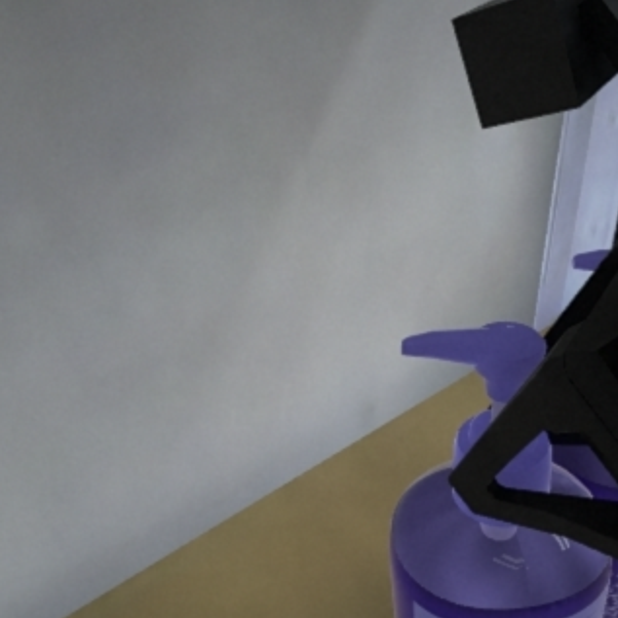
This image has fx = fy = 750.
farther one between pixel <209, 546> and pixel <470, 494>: pixel <209, 546>
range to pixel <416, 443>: 470 mm
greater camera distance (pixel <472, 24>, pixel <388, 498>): pixel <388, 498>
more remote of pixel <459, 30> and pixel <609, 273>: pixel <609, 273>
